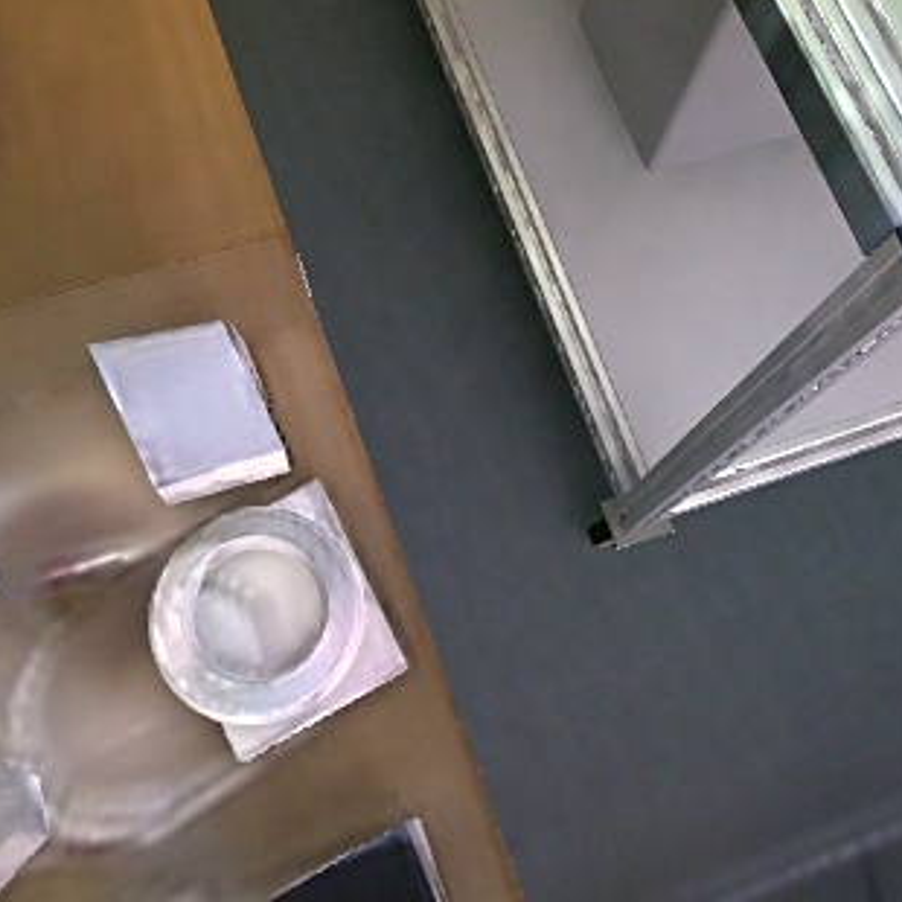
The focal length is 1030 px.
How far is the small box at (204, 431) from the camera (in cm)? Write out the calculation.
Physical span: about 9.6 cm
Edge pixels: (160, 331), (229, 488)
Span in the image = sqrt((229 - 160)^2 + (488 - 331)^2) = 171 px
Distance = focal length * physical span / span in the image = 1030 * 9.6 / 171 = 57.8 cm
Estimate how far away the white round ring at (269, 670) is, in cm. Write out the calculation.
Physical span: about 12.0 cm
Edge pixels: (212, 518), (310, 724)
Span in the image = sqrt((310 - 212)^2 + (724 - 518)^2) = 228 px
Distance = focal length * physical span / span in the image = 1030 * 12.0 / 228 = 54.2 cm
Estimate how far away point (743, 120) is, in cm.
133.7
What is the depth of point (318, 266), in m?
1.476
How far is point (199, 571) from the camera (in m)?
0.551
